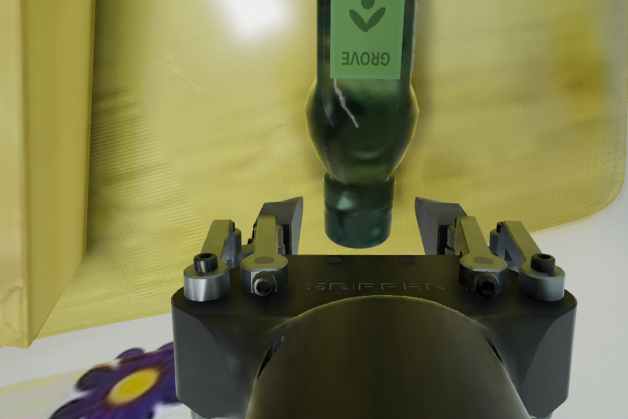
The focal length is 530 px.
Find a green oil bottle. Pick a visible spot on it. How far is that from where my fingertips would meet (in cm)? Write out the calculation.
Where the fingertips would meet: pixel (359, 202), depth ≈ 23.7 cm
Green oil bottle: pixel (350, 83), depth ≈ 19.6 cm
Ahead = object depth - fingertip depth = 19.6 - 23.7 = -4.1 cm
Right of the fingertips ≈ -0.4 cm
Down from the fingertips ≈ -4.8 cm
Distance = sqrt(ahead^2 + right^2 + down^2) = sqrt((-4.1)^2 + (-0.4)^2 + (-4.8)^2) = 6.3 cm
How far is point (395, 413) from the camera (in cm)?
6.3
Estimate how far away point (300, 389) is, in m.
0.074
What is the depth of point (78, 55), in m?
0.214
